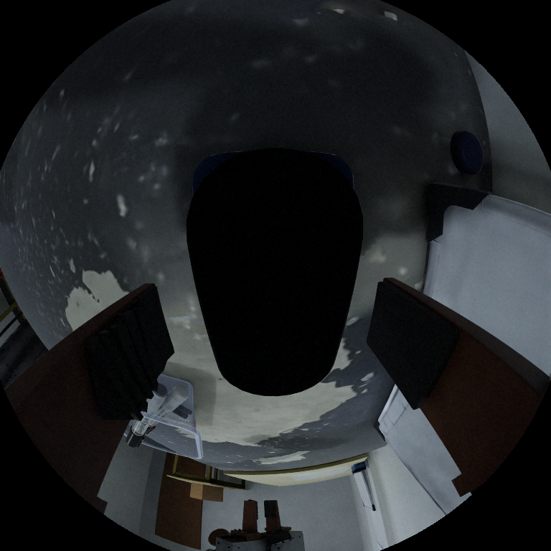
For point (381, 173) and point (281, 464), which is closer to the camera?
point (381, 173)

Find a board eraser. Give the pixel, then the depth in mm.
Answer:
(283, 281), 67 mm

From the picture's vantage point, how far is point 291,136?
8.6 centimetres

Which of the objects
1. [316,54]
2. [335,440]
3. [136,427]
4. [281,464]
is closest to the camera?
[316,54]

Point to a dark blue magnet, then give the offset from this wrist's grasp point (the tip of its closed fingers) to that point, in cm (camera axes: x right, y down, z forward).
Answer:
(468, 151), offset (13.0, -9.8, 0.7)

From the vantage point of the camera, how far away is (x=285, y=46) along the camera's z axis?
0.06m

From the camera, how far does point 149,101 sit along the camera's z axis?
0.221 feet

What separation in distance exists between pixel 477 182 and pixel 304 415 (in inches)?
12.45

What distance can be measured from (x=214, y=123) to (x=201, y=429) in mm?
376

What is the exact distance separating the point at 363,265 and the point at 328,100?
10.1 cm

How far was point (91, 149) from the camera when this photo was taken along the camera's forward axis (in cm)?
7.3

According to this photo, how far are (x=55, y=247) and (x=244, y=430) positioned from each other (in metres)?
0.33

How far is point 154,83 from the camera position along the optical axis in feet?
0.20

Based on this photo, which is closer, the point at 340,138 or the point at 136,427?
the point at 340,138

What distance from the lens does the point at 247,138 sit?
0.280 feet

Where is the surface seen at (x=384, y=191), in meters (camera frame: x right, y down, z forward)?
(0.064, -0.049, 0.100)

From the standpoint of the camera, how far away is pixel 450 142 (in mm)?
81

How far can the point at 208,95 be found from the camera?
0.07 m

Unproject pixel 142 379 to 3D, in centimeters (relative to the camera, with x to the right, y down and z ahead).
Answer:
(-3.5, 2.8, 4.1)
